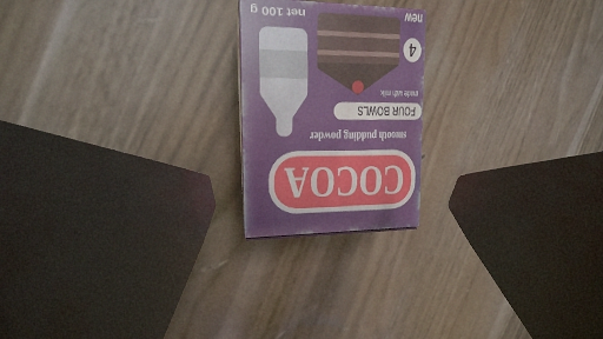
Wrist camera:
### How far would I have to move to get from the purple package at (335, 79) to the spot at pixel (388, 8) in a straight line? In inches, please. Format: JSON
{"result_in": 1.3}

### If you measured straight from the spot at pixel (121, 31) to the spot at pixel (587, 256) with a ruler, what would you get? In inches, please. Format: JSON
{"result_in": 6.1}

### How far is the spot at pixel (260, 102) from the spot at pixel (490, 291)? In inches, please. Format: JSON
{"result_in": 7.7}

### Between the spot at pixel (587, 256) and the purple package at (335, 79), which is further from where the shot was taken? Format: JSON
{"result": "purple package at (335, 79)"}

### Can you estimate how far the spot at pixel (113, 14) is from the spot at pixel (353, 206)? In inches, please. Format: JSON
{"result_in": 4.8}

### does the camera sit more than 9 in from the spot at pixel (353, 206)
Format: JSON
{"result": false}

### Give me the range from the camera to the spot at pixel (113, 14). In inches, please. Format: JSON
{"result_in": 4.7}

